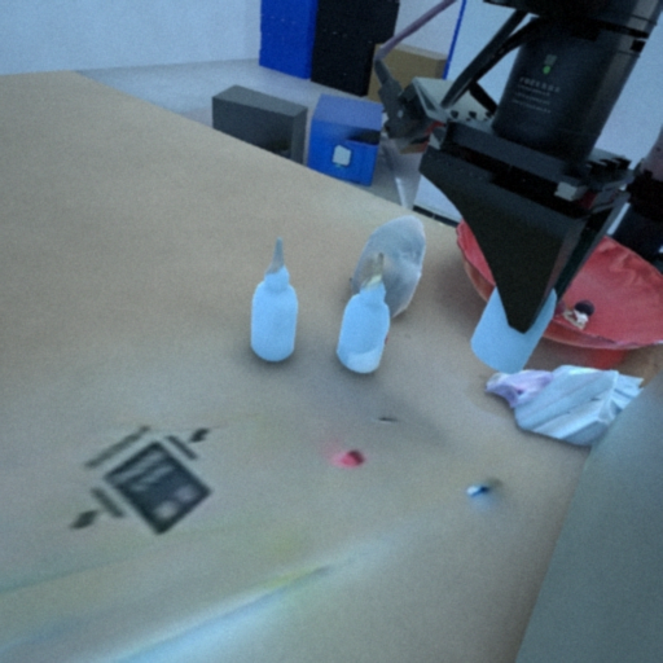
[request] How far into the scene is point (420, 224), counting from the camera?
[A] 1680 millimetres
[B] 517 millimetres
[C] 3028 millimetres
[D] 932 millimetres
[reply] B
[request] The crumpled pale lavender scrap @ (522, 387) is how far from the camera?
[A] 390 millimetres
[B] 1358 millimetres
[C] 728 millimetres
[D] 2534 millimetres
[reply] A
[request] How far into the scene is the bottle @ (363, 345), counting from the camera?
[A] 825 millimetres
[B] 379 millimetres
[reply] B
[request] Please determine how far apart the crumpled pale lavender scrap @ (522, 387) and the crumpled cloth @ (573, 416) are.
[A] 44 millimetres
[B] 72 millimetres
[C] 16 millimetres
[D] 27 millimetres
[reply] A
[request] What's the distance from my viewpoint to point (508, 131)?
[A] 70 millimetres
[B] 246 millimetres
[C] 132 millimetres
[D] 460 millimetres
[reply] B
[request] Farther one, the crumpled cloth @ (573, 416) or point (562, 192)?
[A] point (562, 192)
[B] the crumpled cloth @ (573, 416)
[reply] B
